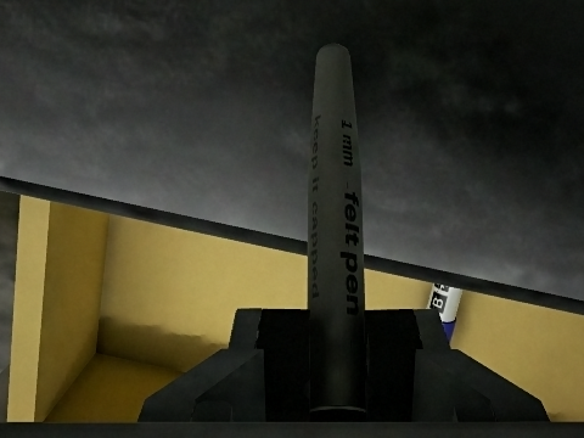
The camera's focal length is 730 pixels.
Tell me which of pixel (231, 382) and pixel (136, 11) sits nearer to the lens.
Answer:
pixel (231, 382)
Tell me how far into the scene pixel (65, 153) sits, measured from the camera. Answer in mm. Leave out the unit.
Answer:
228
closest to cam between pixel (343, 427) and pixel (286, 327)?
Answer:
pixel (343, 427)
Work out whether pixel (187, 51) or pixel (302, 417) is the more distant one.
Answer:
pixel (187, 51)
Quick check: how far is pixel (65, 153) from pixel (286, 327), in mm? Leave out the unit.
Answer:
122
